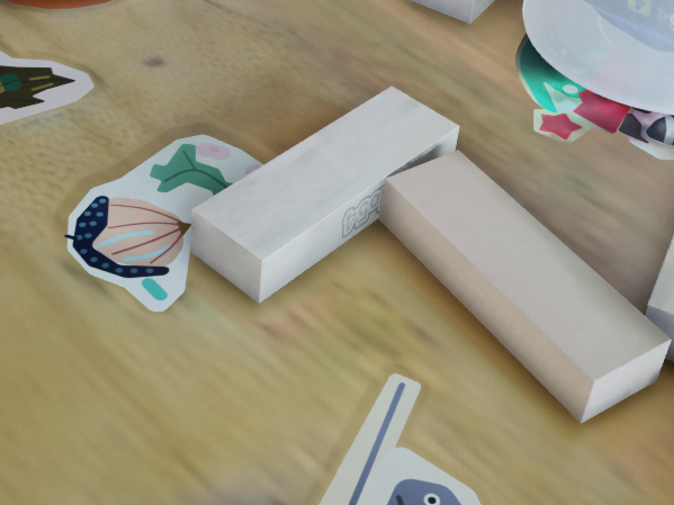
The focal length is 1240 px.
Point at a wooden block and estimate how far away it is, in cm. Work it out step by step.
Pixel: (281, 209)
Edges: (294, 146), (357, 233)
Span in the image = sqrt((357 - 294)^2 + (233 - 146)^2) = 107 px
Real span: about 2.8 cm
Depth = focal length * real span / span in the image = 1240 * 2.8 / 107 = 32.4 cm
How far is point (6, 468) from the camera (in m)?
0.26
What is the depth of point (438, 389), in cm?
28.0
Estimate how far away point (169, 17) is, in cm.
39.2
